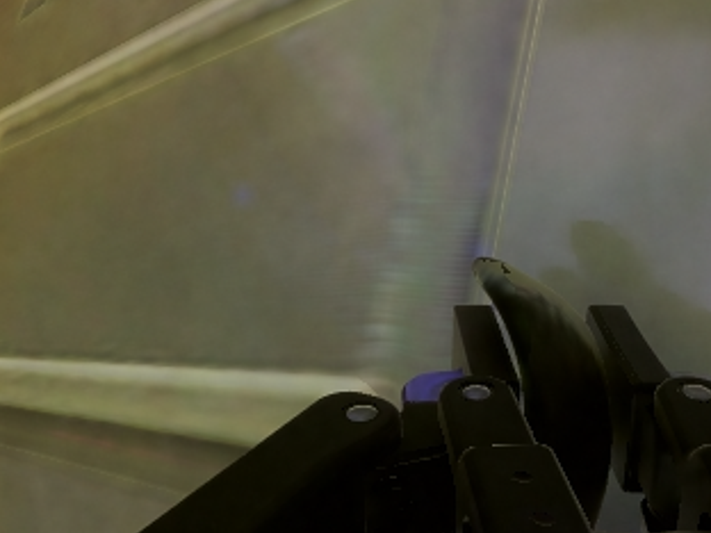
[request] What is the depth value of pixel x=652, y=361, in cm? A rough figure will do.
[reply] Approximately 14 centimeters.
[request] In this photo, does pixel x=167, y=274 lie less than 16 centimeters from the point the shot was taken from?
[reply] No.
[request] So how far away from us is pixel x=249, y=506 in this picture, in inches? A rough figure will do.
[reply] Approximately 4 inches.
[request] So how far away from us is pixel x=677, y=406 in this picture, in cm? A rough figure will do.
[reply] Approximately 12 centimeters.
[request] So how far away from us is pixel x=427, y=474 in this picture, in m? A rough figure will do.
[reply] Approximately 0.12 meters.
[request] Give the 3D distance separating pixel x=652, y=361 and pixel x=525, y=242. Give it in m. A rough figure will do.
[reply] Approximately 0.09 meters.
